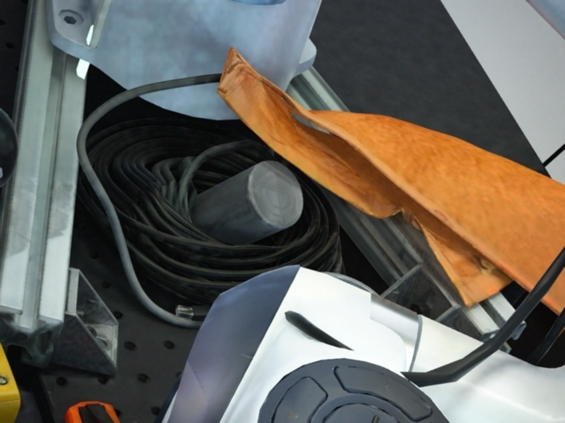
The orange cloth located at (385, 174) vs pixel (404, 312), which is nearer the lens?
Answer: pixel (404, 312)
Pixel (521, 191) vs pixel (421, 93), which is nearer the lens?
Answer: pixel (521, 191)
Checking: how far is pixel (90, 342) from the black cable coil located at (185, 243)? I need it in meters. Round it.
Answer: 0.1 m
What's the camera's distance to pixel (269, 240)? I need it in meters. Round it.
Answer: 1.3 m
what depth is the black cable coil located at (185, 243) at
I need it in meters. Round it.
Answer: 1.2 m
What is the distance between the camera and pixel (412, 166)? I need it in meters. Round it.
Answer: 1.2 m
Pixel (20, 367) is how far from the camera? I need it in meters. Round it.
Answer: 1.1 m
